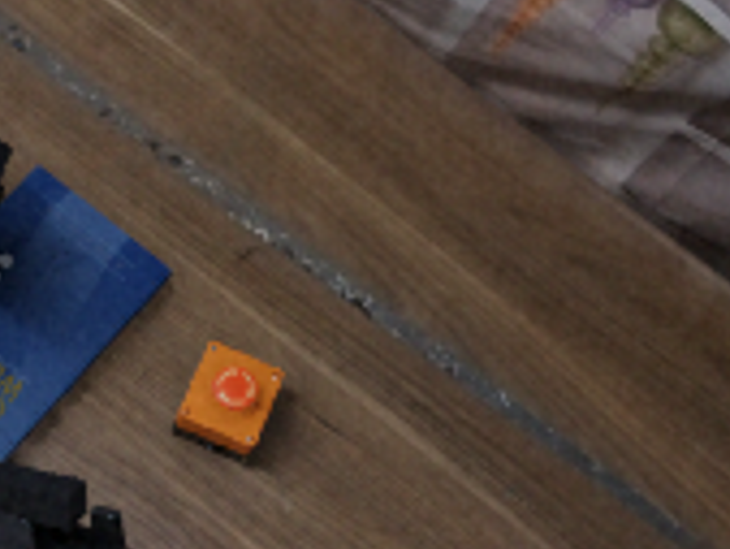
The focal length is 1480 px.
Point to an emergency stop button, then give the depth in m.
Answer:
[239,382], 1.273 m

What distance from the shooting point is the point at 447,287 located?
1447 mm

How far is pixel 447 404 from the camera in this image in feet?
4.60

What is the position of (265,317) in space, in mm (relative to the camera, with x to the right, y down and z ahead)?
(-94, 40, 1390)

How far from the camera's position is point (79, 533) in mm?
987

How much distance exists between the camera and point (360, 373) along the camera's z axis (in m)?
1.39

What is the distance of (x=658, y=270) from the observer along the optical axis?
1.51 meters

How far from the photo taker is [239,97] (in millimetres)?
1467

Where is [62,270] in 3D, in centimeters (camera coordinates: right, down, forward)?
(-27.6, -0.5, 133.3)

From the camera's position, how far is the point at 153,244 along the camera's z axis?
138.9 centimetres

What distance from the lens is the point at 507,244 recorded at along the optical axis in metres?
1.48
